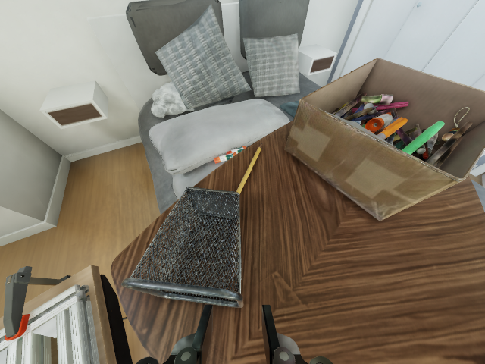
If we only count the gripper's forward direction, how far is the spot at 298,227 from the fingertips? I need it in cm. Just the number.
10.0
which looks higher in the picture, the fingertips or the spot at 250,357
the fingertips
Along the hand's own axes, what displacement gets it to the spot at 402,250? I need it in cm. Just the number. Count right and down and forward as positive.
[22.4, -2.3, 8.1]
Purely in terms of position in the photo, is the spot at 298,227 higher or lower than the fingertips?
higher
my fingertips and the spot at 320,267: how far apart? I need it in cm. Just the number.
12.9
